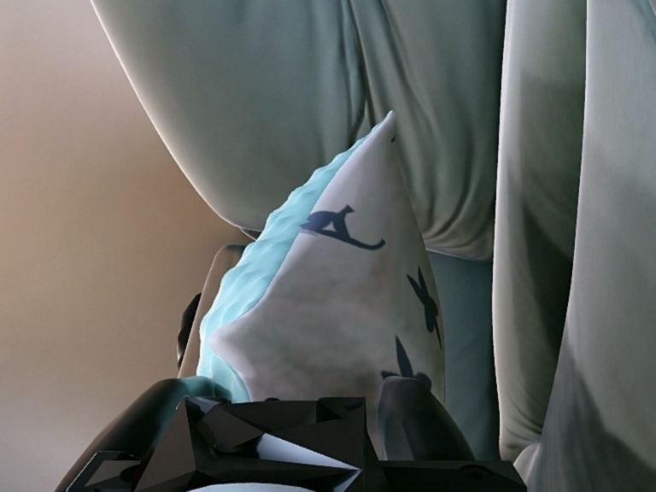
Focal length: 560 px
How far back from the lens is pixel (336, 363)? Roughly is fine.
approximately 7 inches
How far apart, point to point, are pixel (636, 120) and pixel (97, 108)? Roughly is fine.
approximately 47 inches
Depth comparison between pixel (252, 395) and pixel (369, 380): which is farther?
pixel (369, 380)
